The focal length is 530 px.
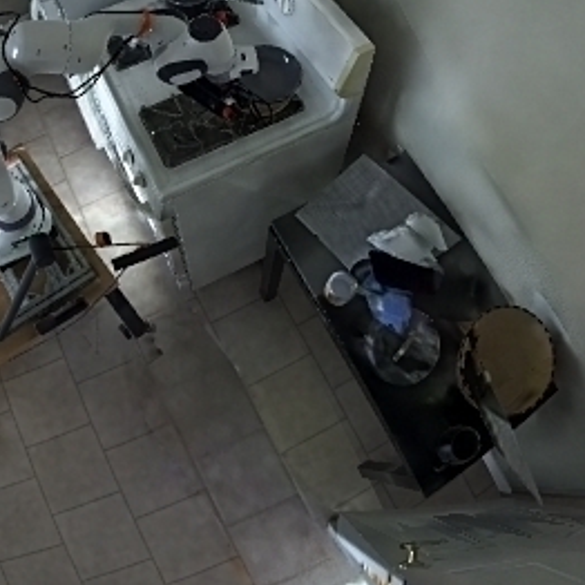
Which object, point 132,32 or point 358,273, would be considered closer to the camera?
point 132,32

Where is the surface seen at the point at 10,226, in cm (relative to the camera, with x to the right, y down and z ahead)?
(-74.9, -15.6, 125.2)

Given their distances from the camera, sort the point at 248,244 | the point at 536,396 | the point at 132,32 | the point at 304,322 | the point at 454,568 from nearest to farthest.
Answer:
the point at 132,32 → the point at 454,568 → the point at 536,396 → the point at 248,244 → the point at 304,322

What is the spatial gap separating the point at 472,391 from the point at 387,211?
589mm

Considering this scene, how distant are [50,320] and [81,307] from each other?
0.312 ft

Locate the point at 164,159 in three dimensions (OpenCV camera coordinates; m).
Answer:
(-0.343, -0.356, 1.347)

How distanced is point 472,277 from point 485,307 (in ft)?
0.312

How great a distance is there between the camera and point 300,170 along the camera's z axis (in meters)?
1.612

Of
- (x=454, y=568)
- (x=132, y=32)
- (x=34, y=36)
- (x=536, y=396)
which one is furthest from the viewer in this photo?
(x=536, y=396)

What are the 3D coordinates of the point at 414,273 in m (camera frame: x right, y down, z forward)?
(0.344, -0.042, 1.474)

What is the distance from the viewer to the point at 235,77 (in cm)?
110.8

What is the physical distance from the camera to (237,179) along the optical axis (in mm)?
1438

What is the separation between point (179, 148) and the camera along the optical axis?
1.378m

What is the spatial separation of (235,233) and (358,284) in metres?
0.544

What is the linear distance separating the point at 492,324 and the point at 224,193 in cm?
84.3

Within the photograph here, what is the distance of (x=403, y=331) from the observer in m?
1.433

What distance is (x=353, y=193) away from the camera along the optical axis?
1.556 metres

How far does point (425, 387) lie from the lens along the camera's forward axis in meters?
1.427

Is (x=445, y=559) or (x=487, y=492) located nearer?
(x=445, y=559)

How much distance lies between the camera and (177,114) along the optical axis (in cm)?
135.5

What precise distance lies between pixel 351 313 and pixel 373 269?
5.33 inches

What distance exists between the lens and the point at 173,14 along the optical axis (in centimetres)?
99.5

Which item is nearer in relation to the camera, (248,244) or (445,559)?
(445,559)
